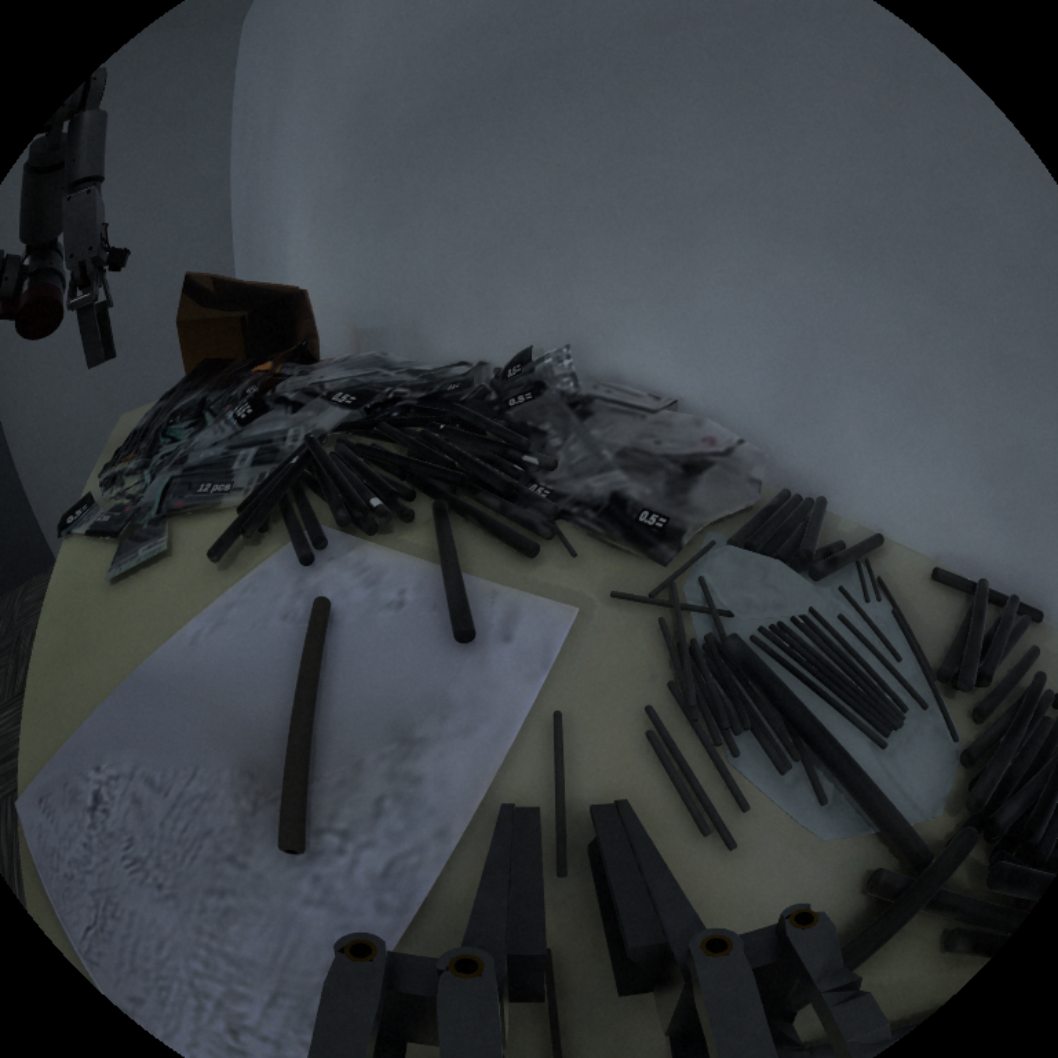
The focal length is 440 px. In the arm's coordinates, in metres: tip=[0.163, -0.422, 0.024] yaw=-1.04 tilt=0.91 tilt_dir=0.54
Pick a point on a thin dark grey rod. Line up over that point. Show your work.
Thin dark grey rod: pixel (559, 770)
Going straight down, the gripper lands at: (561, 846)
Error right in the image ≈ 0.001 m
Error up in the image ≈ 0.031 m
Image right, in the arm's axes = (cos(yaw), sin(yaw)) = (cos(-1.04), sin(-1.04)) = (0.506, -0.862)
Image up, in the arm's axes = (-sin(yaw), cos(yaw)) = (0.862, 0.506)
Move = error right * image right + error up * image up = 0.001 * (0.506, -0.862) + 0.031 * (0.862, 0.506) = (0.027, 0.015) m
Goal = tip + move = (0.163, -0.422) + (0.027, 0.015) = (0.190, -0.407) m
Length of the move = sqrt(0.027^2 + 0.015^2) = 0.031 m
Lined up before moving (within 0.02 m)? 0.031 >= 0.02, so no
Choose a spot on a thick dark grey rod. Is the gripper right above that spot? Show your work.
Thick dark grey rod: pixel (858, 776)
Going straight down, the gripper lands at: (561, 846)
Error right in the image ≈ 0.120 m
Error up in the image ≈ 0.003 m
Image right, in the arm's axes = (cos(yaw), sin(yaw)) = (cos(-1.04), sin(-1.04)) = (0.506, -0.862)
Image up, in the arm's axes = (-sin(yaw), cos(yaw)) = (0.862, 0.506)
Move = error right * image right + error up * image up = 0.120 * (0.506, -0.862) + 0.003 * (0.862, 0.506) = (0.063, -0.102) m
Goal = tip + move = (0.163, -0.422) + (0.063, -0.102) = (0.226, -0.524) m
Length of the move = sqrt(0.063^2 + (-0.102)^2) = 0.120 m
Lined up (within 0.02 m)? 0.120 >= 0.02, so no
